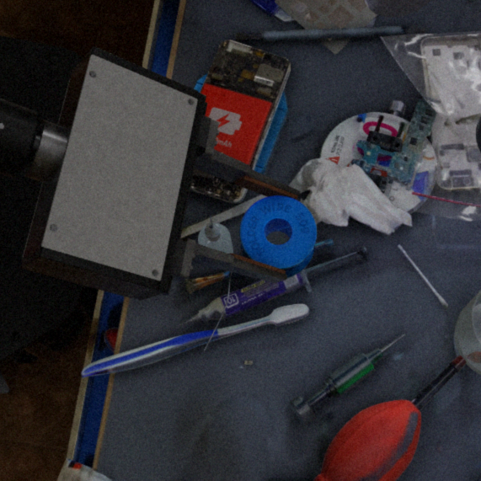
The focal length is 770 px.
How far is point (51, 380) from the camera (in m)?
1.370
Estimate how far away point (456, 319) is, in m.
0.661
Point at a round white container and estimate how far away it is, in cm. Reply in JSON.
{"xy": [398, 127], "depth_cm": 70.0}
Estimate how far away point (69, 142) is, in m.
0.472
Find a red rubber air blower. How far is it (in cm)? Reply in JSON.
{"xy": [374, 446], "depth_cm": 57.6}
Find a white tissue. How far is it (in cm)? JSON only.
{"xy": [325, 184], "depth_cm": 66.1}
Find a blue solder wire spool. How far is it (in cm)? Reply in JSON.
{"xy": [253, 229], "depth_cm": 56.4}
